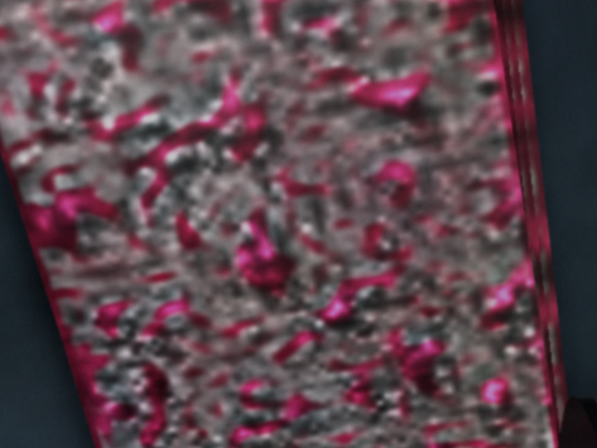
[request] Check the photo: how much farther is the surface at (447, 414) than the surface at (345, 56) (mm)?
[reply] about 24 millimeters
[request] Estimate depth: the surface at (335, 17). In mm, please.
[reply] about 141 millimeters
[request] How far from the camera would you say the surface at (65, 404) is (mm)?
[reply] about 169 millimeters
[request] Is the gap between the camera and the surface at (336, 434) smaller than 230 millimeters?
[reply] yes
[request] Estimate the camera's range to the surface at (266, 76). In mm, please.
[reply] about 144 millimeters
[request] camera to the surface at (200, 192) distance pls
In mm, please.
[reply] about 150 millimeters
